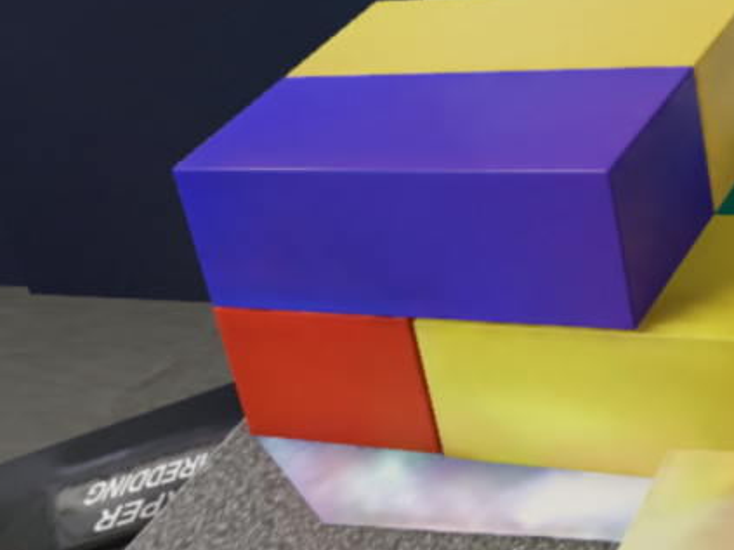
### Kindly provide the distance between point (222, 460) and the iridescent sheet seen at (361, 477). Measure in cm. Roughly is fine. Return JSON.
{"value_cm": 7}

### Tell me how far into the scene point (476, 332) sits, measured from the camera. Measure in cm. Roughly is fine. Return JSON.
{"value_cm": 67}

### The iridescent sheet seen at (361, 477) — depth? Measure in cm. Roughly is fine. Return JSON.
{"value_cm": 71}

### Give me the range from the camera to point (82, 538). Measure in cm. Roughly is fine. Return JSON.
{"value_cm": 136}

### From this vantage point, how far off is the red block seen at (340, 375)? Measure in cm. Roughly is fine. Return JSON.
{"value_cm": 72}

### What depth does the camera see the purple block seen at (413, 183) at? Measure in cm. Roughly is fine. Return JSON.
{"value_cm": 65}

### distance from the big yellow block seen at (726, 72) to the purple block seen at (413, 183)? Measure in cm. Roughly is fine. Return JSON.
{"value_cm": 15}

